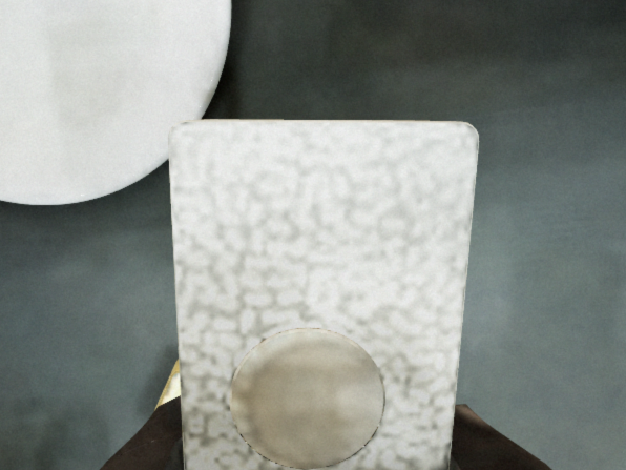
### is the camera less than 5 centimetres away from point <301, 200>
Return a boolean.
false

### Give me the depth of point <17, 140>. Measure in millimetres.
The depth is 132 millimetres.

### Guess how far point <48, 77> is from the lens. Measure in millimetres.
131 millimetres, roughly.

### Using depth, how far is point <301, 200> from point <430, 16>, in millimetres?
They're about 99 millimetres apart.

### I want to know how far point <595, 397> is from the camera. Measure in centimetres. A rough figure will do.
It's 17 centimetres away.

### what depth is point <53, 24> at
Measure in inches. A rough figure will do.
5 inches, roughly.

